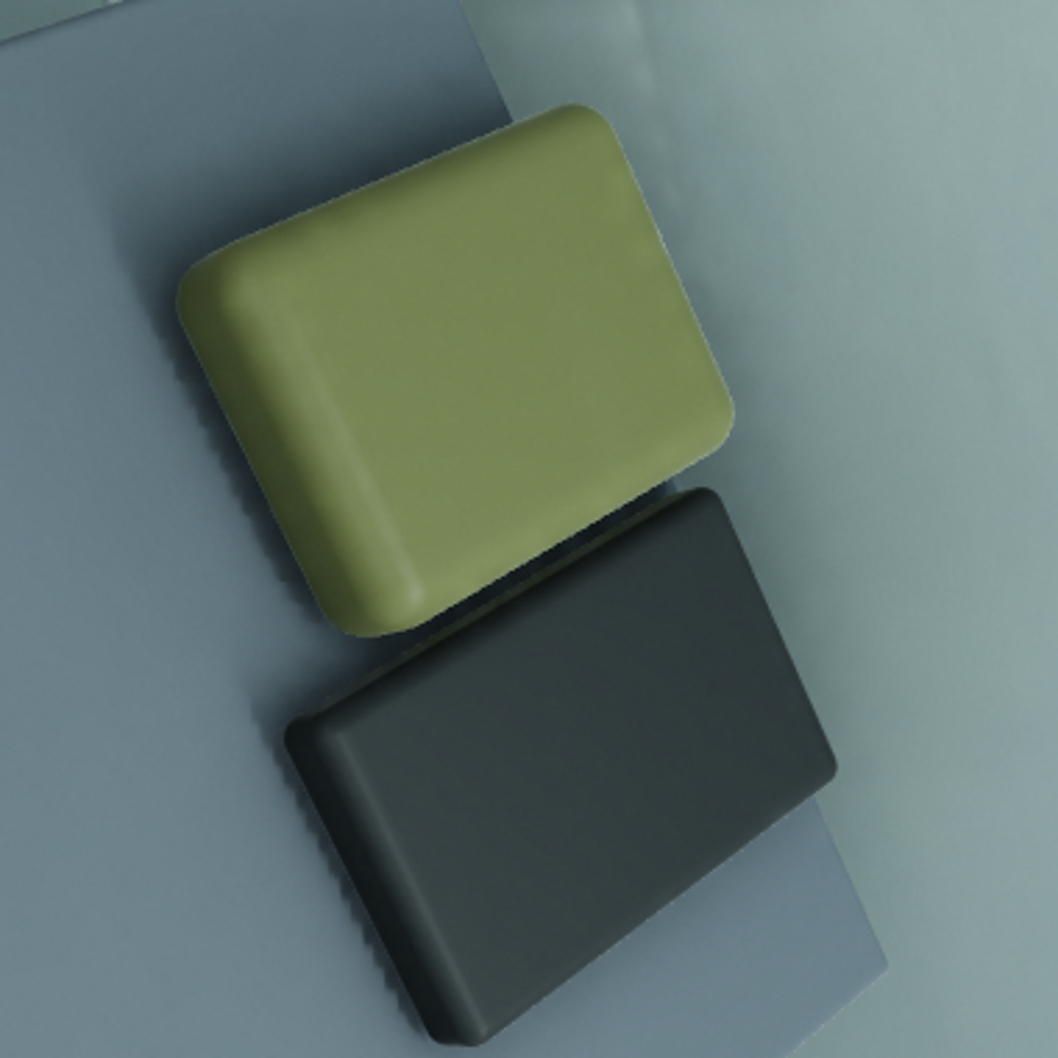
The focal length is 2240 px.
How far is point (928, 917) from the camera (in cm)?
100.5
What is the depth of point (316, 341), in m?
0.673
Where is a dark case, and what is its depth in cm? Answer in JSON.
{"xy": [561, 708], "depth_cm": 74.0}
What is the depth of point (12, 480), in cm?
66.2
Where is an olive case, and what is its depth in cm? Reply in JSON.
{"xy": [405, 341], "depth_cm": 69.3}
